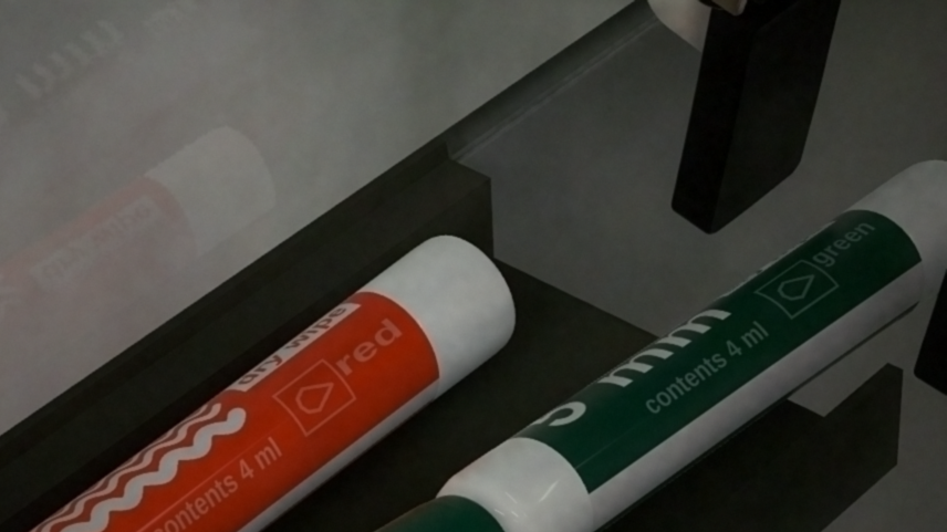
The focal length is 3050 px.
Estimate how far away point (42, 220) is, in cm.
37.8
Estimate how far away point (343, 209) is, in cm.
42.3
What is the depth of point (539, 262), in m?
0.47
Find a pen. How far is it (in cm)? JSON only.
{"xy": [590, 455], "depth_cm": 37.6}
